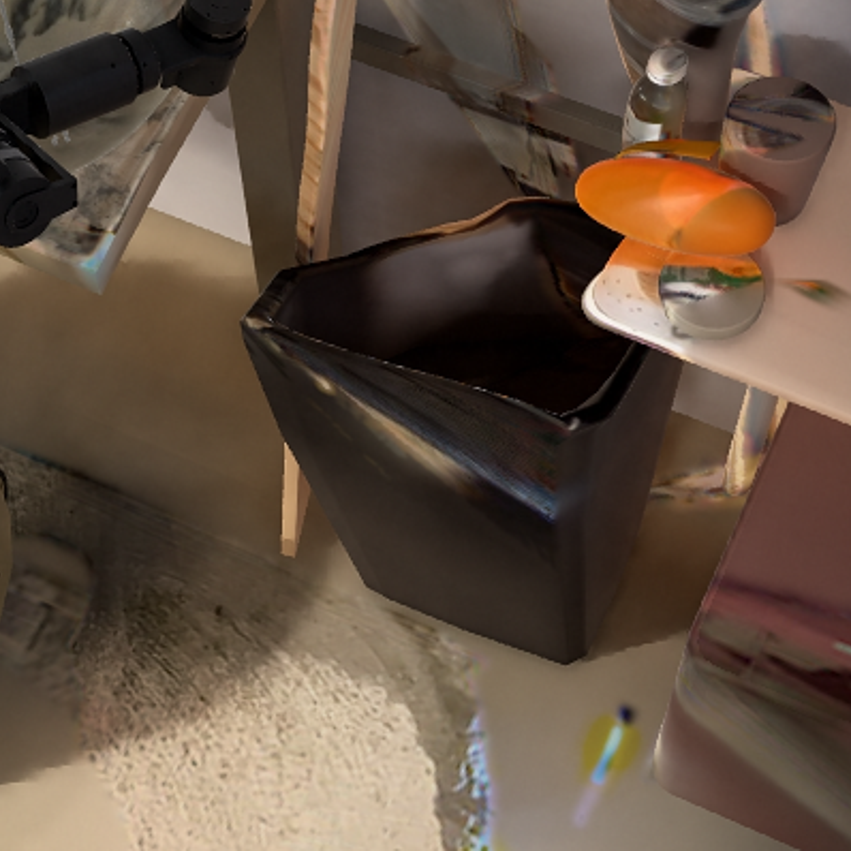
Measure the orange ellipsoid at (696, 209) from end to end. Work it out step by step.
True span ≈ 19.8 cm
Edge pixels: (577, 180), (773, 229)
Apparent span = √((773 − 577)² + (229 − 180)²) = 202 px
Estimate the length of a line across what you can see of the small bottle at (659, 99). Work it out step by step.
True span ≈ 5.2 cm
Edge pixels: (631, 95), (686, 103)
Apparent span = √((686 − 631)² + (103 − 95)²) = 56 px
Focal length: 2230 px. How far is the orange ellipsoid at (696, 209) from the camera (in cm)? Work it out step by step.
Depth = focal length × true span / apparent span = 2230 × 19.8 / 202 = 218.6 cm
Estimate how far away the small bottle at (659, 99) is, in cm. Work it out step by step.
Depth = focal length × true span / apparent span = 2230 × 5.2 / 56 = 207.1 cm
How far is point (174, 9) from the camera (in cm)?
242.7
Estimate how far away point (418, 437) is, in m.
2.38
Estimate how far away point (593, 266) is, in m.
2.44
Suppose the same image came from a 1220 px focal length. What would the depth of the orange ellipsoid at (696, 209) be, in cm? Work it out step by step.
Depth = focal length × true span / apparent span = 1220 × 19.8 / 202 = 119.6 cm
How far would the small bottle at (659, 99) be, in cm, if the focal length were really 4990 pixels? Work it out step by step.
Depth = focal length × true span / apparent span = 4990 × 5.2 / 56 = 463.4 cm
